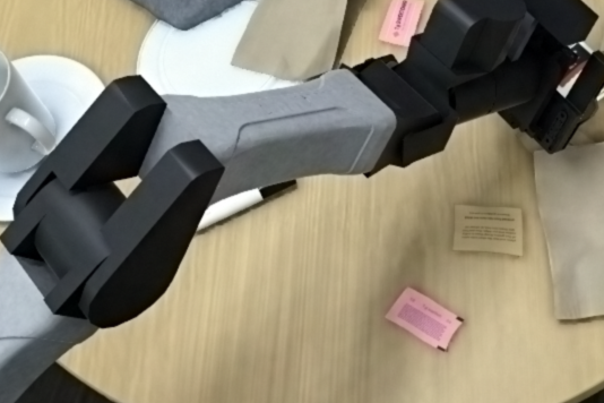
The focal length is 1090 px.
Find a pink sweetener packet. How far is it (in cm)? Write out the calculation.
Location: (414, 311)
Endpoints: (396, 301), (452, 335)
Span in pixels = sqrt((452 - 396)^2 + (335 - 301)^2) = 66 px
Real span ≈ 5.8 cm
Depth = focal length * real span / span in pixels = 1090 * 5.8 / 66 = 95.8 cm
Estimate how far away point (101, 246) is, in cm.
63.6
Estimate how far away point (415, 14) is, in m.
1.11
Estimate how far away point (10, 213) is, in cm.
107.5
